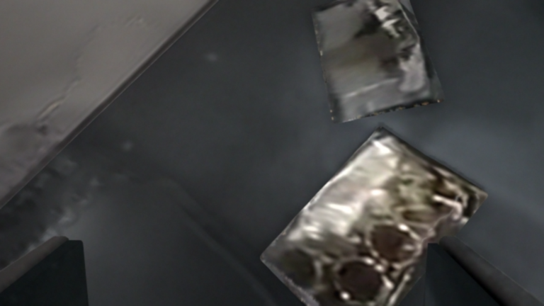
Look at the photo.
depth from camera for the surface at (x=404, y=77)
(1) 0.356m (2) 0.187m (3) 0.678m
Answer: (2) 0.187m
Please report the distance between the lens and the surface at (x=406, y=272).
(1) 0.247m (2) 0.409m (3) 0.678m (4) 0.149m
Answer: (4) 0.149m
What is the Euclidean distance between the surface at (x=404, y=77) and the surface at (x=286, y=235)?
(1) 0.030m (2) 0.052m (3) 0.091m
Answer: (3) 0.091m
